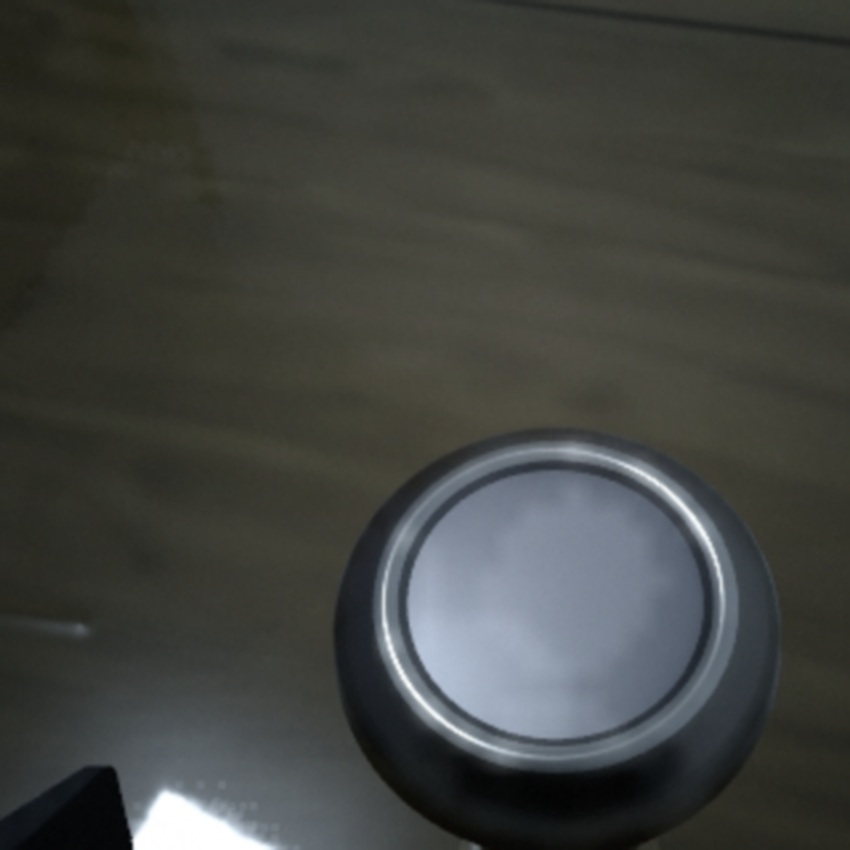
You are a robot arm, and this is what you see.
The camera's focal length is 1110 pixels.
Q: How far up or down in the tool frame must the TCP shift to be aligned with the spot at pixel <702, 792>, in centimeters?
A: 2.0 down
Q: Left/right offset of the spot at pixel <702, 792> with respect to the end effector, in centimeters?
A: 1.9 to the right
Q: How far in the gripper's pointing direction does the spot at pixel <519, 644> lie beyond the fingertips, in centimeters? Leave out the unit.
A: 3.7
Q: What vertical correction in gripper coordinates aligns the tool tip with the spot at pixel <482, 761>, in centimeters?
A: 1.4 down
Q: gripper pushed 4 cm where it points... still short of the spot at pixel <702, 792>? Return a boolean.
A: false
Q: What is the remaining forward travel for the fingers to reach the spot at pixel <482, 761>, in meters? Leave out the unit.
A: 0.023
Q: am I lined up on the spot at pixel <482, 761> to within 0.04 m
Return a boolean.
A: true
